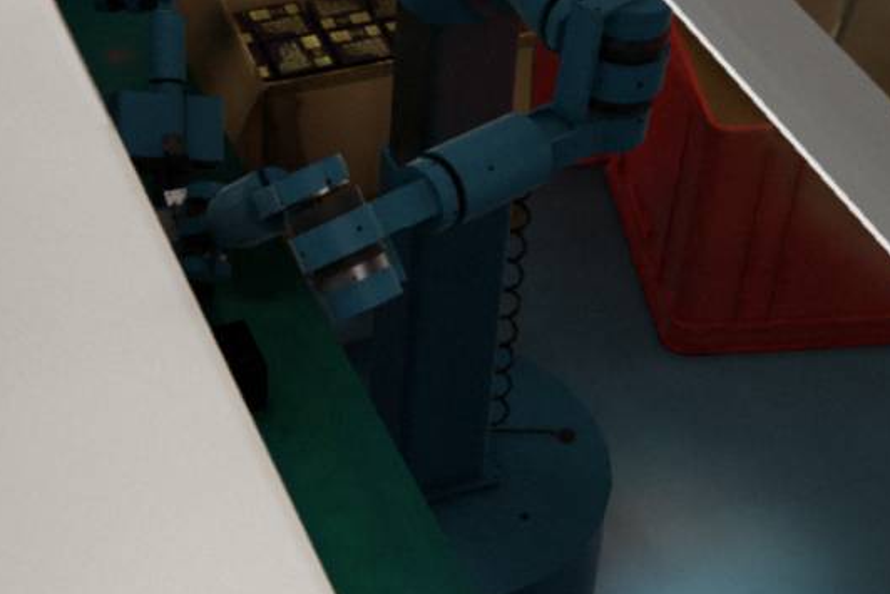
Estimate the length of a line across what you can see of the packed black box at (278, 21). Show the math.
Actual size: about 8.7 cm
Edge pixels: (254, 26), (305, 17)
Apparent size = sqrt((305 - 254)^2 + (26 - 17)^2) = 52 px
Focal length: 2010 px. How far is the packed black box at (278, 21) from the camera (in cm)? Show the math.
Depth = focal length * actual size / apparent size = 2010 * 8.7 / 52 = 336.3 cm
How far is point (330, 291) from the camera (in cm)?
189.8
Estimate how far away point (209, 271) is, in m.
2.15
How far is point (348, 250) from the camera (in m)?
1.89
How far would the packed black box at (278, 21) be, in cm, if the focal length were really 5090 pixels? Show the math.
Depth = focal length * actual size / apparent size = 5090 * 8.7 / 52 = 851.6 cm
